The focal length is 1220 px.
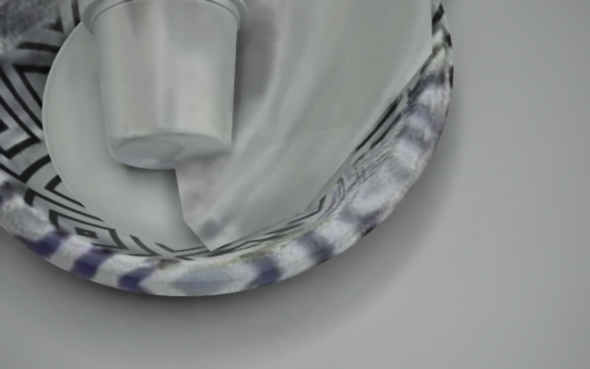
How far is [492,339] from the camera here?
359 millimetres

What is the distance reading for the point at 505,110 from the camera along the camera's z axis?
39.4cm

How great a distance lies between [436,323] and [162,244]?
8.4 centimetres

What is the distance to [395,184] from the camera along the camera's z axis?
0.340 meters

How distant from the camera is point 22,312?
0.365m

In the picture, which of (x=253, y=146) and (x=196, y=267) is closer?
(x=196, y=267)

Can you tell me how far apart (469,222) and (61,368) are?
0.427 feet

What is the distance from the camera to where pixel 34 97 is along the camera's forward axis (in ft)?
1.253

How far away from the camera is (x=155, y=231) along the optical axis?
0.373 metres

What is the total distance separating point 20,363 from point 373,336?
0.104 metres

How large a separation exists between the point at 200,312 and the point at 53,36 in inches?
4.02

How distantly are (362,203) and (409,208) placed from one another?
0.045 m

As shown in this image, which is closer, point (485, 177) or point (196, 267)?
point (196, 267)

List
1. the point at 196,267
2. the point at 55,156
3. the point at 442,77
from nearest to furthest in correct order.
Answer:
the point at 196,267
the point at 442,77
the point at 55,156

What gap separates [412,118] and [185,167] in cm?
7.2

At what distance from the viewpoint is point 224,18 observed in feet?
1.201

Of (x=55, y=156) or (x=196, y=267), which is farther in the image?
(x=55, y=156)

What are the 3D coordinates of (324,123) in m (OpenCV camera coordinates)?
(0.008, -0.018, 0.354)

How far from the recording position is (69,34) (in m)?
0.396

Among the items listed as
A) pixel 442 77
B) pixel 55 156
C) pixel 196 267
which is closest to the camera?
pixel 196 267

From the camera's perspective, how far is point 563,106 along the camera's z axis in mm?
394

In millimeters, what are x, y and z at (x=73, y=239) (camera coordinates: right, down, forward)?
(-61, 15, 334)

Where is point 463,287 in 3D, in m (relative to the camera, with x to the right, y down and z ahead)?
(0.050, 0.031, 0.367)
